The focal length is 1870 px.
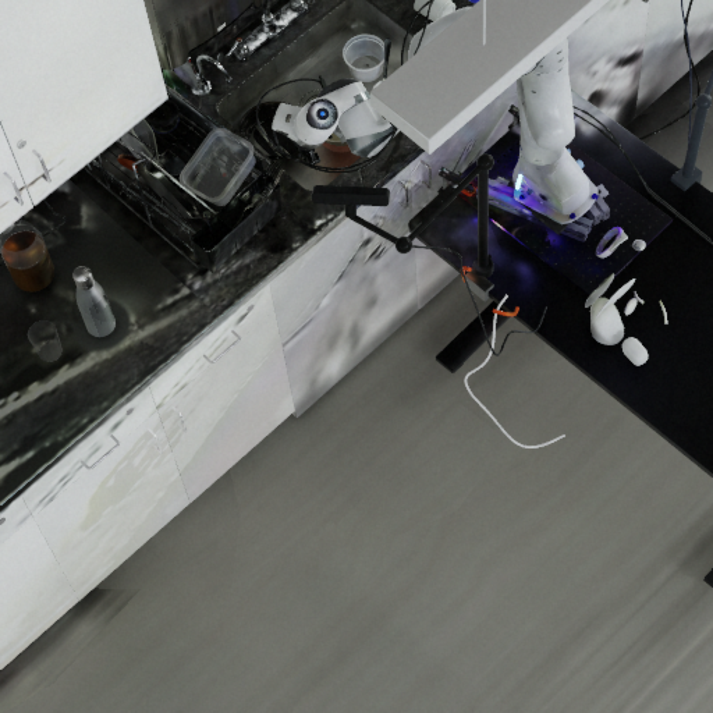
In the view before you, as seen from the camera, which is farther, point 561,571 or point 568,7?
point 561,571

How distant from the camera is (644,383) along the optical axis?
4546 millimetres

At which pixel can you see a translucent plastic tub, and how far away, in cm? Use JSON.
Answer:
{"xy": [357, 56], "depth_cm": 506.4}

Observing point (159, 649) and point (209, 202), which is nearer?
point (209, 202)

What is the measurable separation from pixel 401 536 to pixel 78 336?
1.161 meters

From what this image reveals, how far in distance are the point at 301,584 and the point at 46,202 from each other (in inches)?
50.48

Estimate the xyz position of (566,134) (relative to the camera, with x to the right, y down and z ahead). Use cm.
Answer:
(49.1, -52.0, 439.0)

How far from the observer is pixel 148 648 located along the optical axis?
5090 millimetres

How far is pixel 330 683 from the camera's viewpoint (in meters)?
5.017

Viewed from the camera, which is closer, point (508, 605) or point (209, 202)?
point (209, 202)

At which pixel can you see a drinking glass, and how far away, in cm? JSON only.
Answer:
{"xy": [43, 341], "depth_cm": 455.2}

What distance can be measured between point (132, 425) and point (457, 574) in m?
1.060

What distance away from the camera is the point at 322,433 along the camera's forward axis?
210.76 inches

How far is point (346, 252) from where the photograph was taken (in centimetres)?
487.7

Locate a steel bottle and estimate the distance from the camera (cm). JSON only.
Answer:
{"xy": [96, 297], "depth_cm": 440.6}

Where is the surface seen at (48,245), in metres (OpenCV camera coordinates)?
(-0.771, -0.277, 4.684)

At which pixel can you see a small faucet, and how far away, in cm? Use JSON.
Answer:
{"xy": [202, 81], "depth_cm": 483.2}

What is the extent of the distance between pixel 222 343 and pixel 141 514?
609mm

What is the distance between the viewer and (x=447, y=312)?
550.9cm

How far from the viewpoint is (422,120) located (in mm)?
3059

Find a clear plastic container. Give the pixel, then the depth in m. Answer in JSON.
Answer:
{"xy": [220, 178], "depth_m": 4.587}

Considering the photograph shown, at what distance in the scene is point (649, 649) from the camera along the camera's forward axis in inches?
197.18
